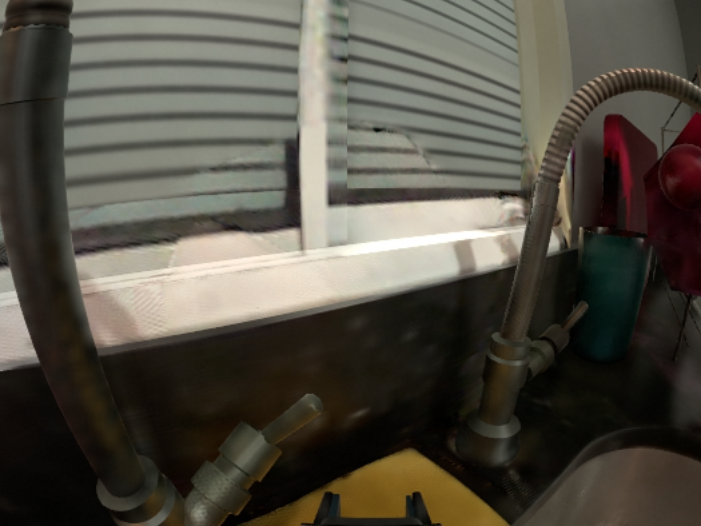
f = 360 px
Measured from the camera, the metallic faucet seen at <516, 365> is 7.9 in away.
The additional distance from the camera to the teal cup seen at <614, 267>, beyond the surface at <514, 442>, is 3.1 in.
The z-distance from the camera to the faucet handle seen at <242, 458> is 4.8 in.
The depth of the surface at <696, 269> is 9.2 in.
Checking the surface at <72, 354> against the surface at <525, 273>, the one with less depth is the surface at <72, 354>.
